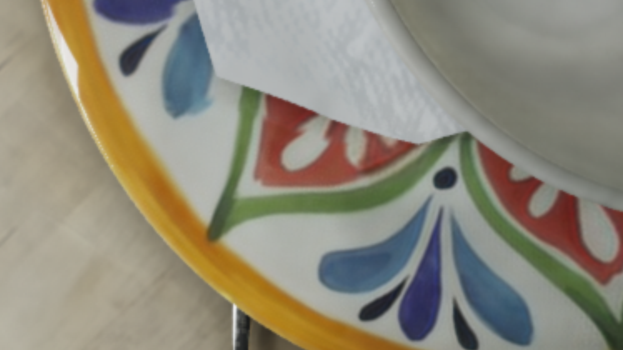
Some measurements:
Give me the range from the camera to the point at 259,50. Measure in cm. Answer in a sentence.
The point at 259,50 lies at roughly 11.1cm from the camera.
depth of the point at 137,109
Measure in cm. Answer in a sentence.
In this image, the depth of the point at 137,109 is roughly 10.7cm.
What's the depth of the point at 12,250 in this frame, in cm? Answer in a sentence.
Measured from the camera, the point at 12,250 is 11.9cm away.
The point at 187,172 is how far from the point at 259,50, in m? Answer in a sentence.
The distance of the point at 259,50 from the point at 187,172 is about 0.036m.
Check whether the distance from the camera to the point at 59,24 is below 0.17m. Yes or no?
yes
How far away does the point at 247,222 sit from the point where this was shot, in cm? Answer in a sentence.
The estimated depth of the point at 247,222 from the camera is 11.4cm.
